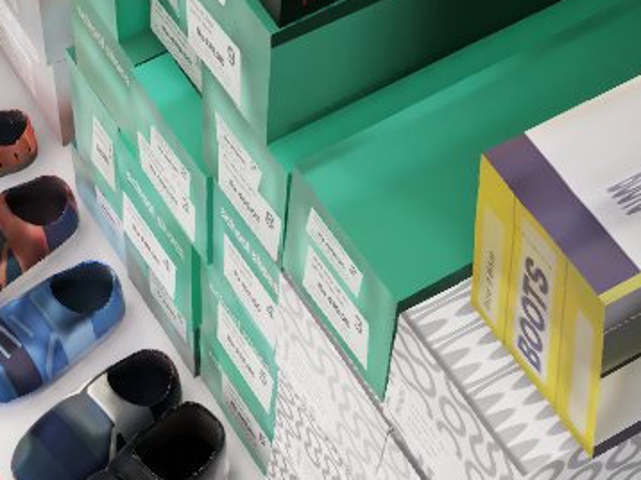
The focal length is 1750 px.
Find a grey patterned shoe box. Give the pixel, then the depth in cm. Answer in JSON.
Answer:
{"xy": [353, 396], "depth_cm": 104.3}

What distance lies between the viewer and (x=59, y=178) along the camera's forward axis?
1.453 meters

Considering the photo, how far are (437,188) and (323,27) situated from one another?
108mm

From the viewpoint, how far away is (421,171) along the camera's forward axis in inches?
37.69

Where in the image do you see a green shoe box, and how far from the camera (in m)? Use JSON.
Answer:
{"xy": [176, 178], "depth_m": 1.184}

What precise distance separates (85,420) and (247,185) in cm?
35.9

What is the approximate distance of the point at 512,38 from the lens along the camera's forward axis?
1.046m

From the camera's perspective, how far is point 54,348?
138.4 centimetres

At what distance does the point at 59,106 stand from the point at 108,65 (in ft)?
0.863

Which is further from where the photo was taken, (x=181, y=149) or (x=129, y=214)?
(x=129, y=214)

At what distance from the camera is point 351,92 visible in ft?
3.296

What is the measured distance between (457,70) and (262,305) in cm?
22.5

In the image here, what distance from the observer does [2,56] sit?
157.8 centimetres

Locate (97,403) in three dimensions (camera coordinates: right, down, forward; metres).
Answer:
(-0.171, 0.125, 1.343)

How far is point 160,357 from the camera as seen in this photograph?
4.560 ft

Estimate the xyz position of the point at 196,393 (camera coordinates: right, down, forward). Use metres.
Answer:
(-0.101, 0.124, 1.418)

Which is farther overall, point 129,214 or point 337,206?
point 129,214

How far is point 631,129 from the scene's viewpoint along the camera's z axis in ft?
2.713

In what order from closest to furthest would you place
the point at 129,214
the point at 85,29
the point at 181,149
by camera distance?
the point at 181,149 → the point at 85,29 → the point at 129,214
